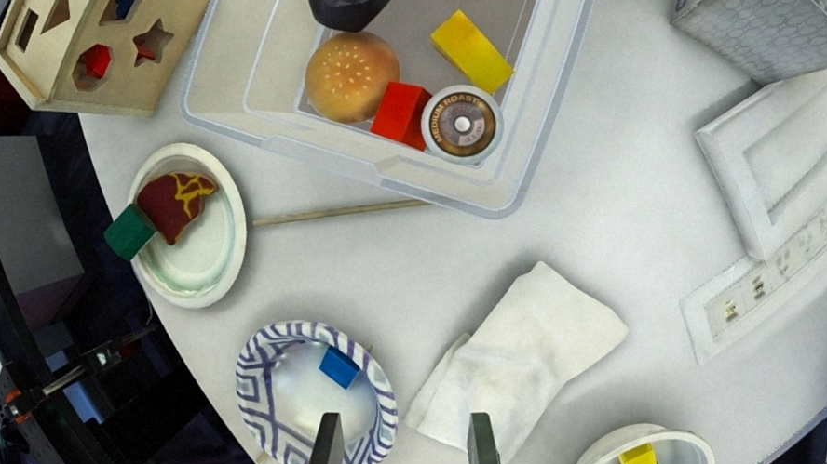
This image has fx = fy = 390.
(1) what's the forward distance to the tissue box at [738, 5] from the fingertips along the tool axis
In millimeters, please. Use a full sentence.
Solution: The axial distance from the jaws to the tissue box at [738, 5] is 87 mm.
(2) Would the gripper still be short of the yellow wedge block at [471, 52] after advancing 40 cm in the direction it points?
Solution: no
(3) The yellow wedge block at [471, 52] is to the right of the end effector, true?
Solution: yes
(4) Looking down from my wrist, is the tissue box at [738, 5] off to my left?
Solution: no
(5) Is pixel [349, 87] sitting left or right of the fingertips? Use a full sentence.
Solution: The lateral correction needed for pixel [349, 87] is to the left.
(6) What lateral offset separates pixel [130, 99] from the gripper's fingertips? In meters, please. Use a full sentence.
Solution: The side-to-side move that centers the gripper on pixel [130, 99] is 0.250 m to the left.
